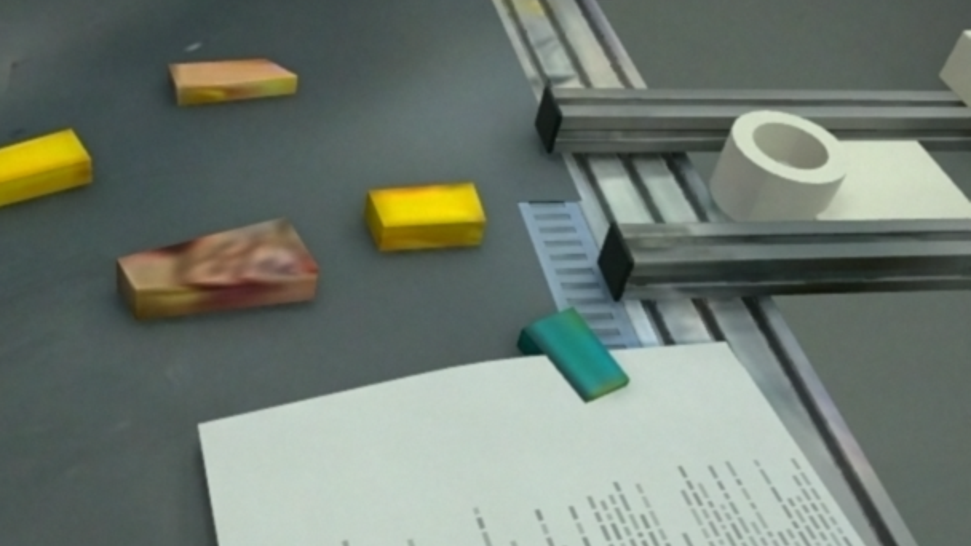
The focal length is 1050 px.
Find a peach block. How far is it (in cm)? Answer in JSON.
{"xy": [241, 72], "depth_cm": 66.8}
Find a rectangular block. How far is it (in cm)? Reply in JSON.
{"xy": [224, 283], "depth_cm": 51.6}
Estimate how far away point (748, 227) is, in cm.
57.5
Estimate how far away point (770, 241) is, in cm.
57.9
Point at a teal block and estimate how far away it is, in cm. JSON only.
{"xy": [575, 364], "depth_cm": 51.0}
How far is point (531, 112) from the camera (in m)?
0.70
